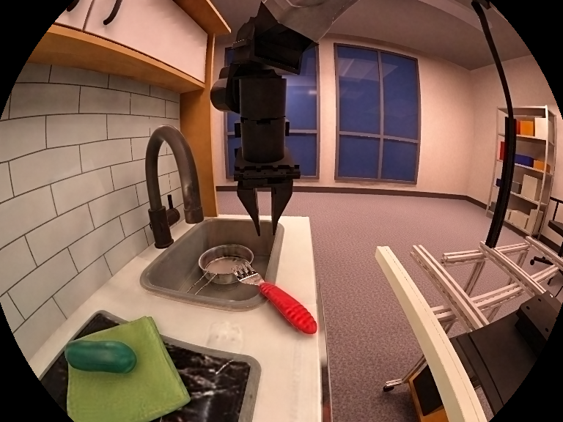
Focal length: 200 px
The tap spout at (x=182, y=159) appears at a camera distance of 7.7 in.
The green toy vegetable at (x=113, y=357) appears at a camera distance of 3.1 in.
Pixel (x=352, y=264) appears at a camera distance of 52.6 in.
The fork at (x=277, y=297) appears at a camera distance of 7.3 in.
